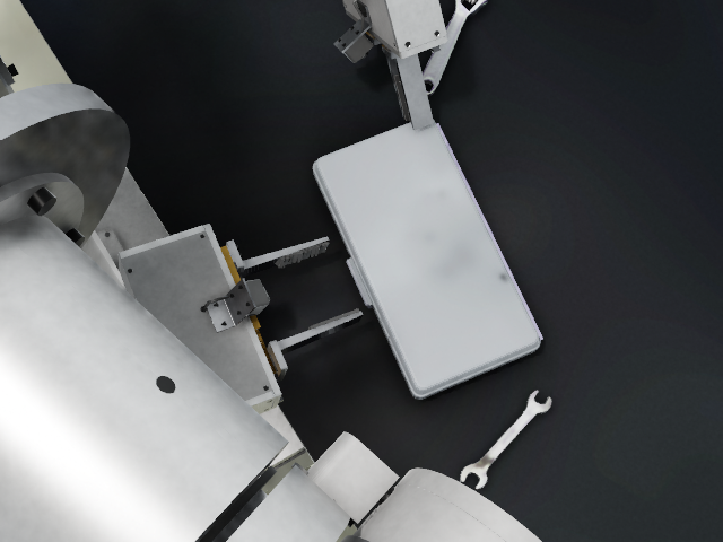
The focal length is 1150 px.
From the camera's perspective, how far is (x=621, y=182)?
1101 mm

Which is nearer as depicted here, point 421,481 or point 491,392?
point 421,481

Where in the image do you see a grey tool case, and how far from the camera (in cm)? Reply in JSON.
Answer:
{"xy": [415, 201], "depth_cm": 105.2}

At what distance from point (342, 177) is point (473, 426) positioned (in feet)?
0.84

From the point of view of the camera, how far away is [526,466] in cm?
101.9

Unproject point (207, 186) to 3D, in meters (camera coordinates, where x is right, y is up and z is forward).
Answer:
(-0.147, 0.080, 1.092)

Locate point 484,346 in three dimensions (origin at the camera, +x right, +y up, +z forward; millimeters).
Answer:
(108, -66, 1012)

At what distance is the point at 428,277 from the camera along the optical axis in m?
1.03

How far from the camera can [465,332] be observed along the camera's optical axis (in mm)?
1016

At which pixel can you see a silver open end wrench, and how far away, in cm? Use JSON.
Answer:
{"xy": [510, 434], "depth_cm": 102.3}

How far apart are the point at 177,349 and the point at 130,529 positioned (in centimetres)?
7.9

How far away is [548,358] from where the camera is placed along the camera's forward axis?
41.28 inches

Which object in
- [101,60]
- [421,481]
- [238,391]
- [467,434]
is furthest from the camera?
[101,60]

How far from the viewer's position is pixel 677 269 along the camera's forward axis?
3.531ft

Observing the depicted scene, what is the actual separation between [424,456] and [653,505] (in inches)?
8.11

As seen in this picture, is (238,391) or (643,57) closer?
(238,391)

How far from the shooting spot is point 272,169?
1099 millimetres

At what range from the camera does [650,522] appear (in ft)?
3.30

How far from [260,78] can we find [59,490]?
2.522 feet
